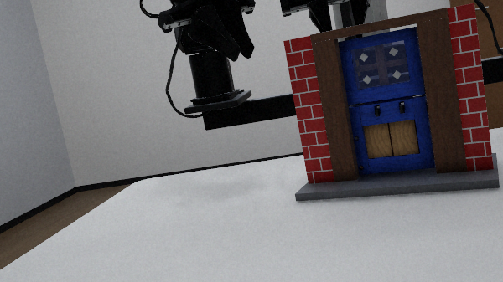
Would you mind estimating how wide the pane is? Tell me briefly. Something like 59mm.
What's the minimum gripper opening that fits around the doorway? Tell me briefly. Something like 207mm.
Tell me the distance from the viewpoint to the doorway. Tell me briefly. The camera is 548mm from the doorway.
